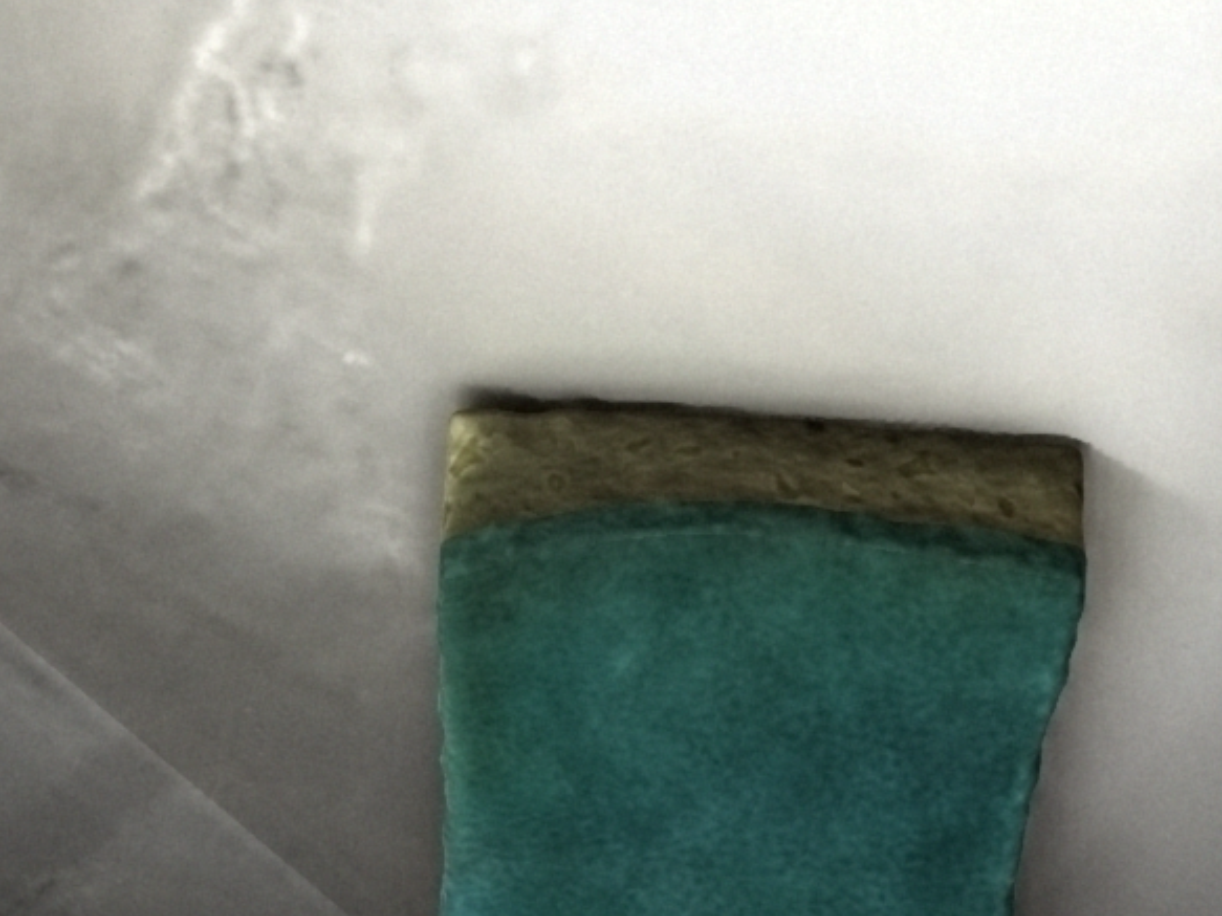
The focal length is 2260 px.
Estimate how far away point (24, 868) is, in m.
0.30
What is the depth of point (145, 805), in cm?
29.7
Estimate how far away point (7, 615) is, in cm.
27.9
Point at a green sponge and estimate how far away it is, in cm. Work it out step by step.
Position in the image: (732, 707)
Edge pixels: (444, 734), (1045, 734)
Apparent size = 1045 - 444 = 601 px
Real size ≈ 6.8 cm
Depth = focal length * real size / apparent size = 2260 * 6.8 / 601 = 25.6 cm
